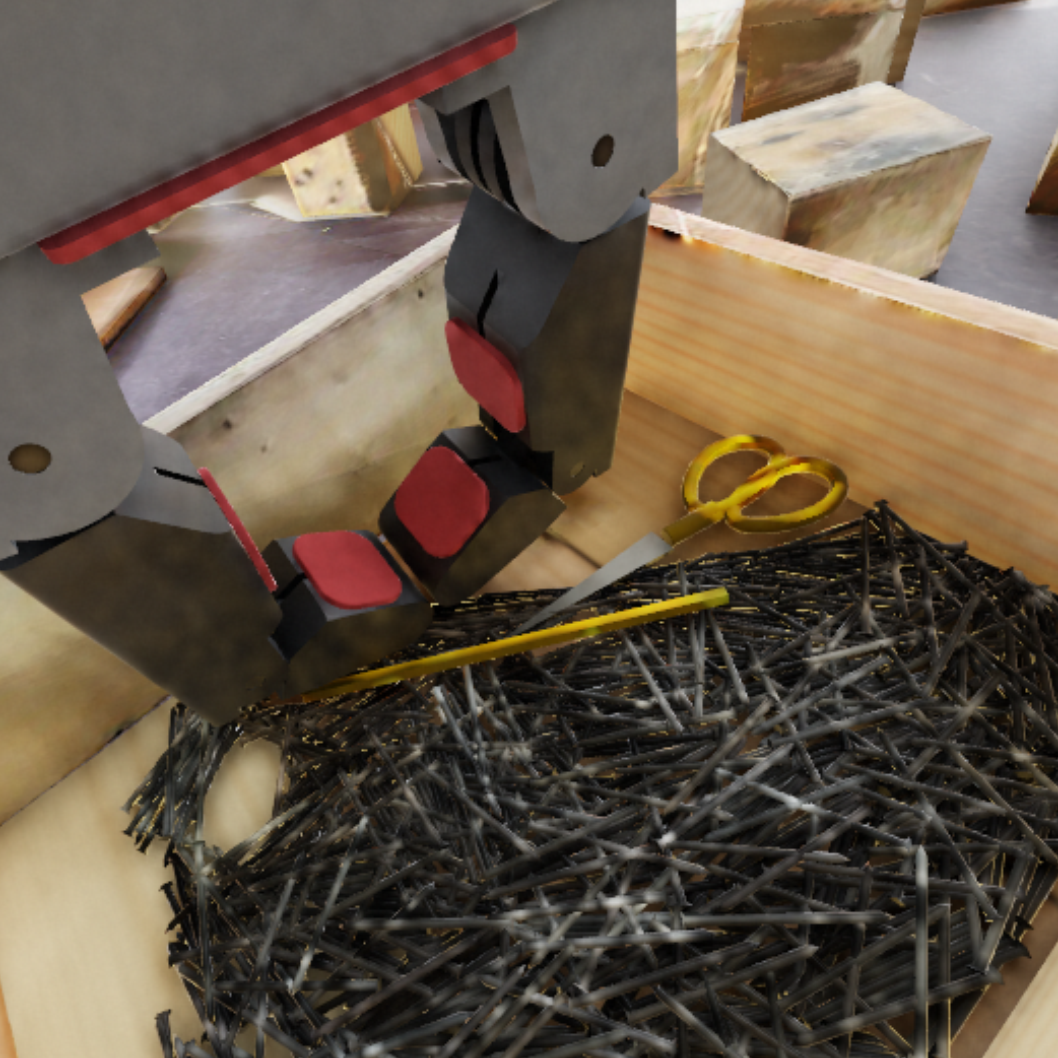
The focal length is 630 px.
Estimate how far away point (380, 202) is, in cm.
52.9
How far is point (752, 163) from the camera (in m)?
0.318
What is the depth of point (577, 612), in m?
0.226
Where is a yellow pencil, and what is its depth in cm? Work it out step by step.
Position in the image: (644, 612)
Edges: (262, 704), (727, 595)
Size in pixels = √((727 − 262)² + (704 − 595)²) = 478 px
Real size ≈ 16.3 cm
Depth = focal length × real size / size in pixels = 630 × 16.3 / 478 = 21.5 cm
